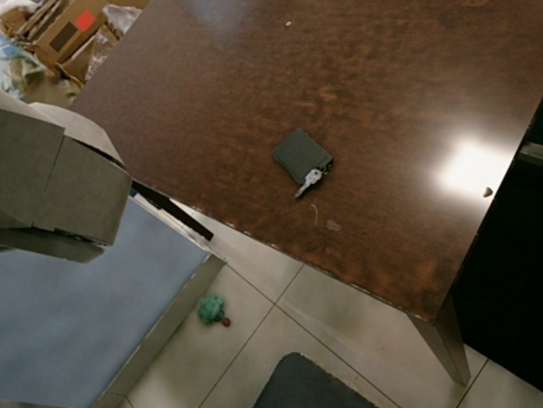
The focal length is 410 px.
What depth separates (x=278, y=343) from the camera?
1330 mm

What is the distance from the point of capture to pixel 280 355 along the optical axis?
130.8 cm

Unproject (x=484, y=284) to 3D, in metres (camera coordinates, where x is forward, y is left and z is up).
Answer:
(1.139, -0.590, -0.221)

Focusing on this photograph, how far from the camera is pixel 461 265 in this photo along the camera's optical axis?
1.584 feet

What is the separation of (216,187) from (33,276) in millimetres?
684

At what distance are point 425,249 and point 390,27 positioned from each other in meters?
0.42

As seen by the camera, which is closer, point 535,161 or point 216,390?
point 535,161

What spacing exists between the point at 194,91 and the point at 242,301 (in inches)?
32.42

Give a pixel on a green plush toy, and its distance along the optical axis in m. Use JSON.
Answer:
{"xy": [207, 305], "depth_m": 1.482}

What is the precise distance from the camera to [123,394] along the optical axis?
1489 millimetres

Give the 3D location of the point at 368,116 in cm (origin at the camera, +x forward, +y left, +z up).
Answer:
(65.1, -15.4, 13.8)

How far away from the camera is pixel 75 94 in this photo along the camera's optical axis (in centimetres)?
230.2

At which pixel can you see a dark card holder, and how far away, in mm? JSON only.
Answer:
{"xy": [305, 169], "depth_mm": 648}

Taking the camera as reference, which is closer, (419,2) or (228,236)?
(419,2)

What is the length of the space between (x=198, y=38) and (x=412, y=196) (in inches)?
27.77

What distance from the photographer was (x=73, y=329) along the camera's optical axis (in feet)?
4.07

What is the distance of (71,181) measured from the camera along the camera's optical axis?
0.26m

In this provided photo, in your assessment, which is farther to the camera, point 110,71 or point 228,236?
point 228,236

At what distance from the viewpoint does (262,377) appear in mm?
1299
